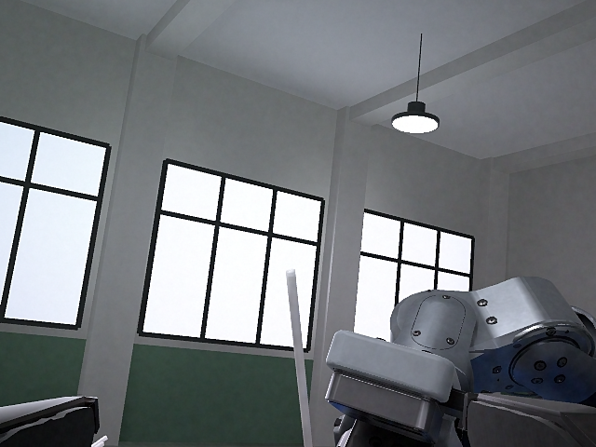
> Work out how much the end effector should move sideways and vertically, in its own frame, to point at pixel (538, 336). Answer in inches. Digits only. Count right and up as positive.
(5.0, -3.0)
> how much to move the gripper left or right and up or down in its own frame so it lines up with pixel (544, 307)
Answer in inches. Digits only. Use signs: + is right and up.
(5.2, -2.5)
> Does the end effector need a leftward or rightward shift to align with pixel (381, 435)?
right
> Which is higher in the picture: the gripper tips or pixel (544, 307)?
pixel (544, 307)
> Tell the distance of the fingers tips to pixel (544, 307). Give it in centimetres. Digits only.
26.9
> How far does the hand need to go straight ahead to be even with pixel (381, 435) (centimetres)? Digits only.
15.9
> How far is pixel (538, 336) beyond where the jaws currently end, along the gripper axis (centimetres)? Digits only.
21.5
